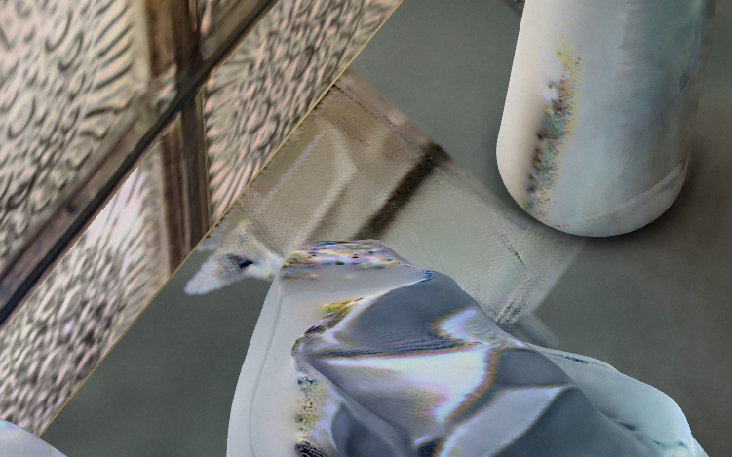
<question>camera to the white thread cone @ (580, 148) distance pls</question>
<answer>Approx. 1.091m.</answer>
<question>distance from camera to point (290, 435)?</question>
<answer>Approx. 0.938m.</answer>
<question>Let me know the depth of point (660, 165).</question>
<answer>Approx. 1.109m.</answer>
